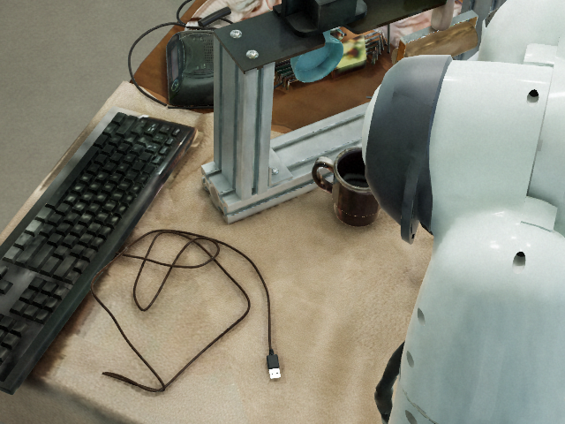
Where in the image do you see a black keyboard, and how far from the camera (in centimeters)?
(71, 256), 125.8 centimeters

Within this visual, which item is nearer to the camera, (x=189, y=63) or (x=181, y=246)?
(x=181, y=246)

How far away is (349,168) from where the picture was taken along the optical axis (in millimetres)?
1330

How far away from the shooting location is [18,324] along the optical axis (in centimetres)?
119.5

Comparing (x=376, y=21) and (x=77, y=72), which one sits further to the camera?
(x=77, y=72)

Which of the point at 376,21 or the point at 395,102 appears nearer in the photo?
the point at 395,102

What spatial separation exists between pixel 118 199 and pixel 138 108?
19.7 cm

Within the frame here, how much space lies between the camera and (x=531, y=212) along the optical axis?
1.904ft

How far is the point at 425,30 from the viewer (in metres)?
1.31

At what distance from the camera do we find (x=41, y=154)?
239.5 centimetres

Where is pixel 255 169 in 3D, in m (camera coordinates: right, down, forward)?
(-0.035, -0.055, 1.291)

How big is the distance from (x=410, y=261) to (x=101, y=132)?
47.5 cm

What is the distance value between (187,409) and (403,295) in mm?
311

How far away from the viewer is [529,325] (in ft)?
1.78

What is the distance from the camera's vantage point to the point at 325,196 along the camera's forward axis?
136.8cm

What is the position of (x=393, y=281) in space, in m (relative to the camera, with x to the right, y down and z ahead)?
(0.142, 0.089, 1.282)

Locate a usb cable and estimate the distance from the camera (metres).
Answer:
[273,365], 1.190 metres

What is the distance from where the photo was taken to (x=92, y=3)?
2743mm

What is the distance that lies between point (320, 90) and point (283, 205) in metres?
0.23
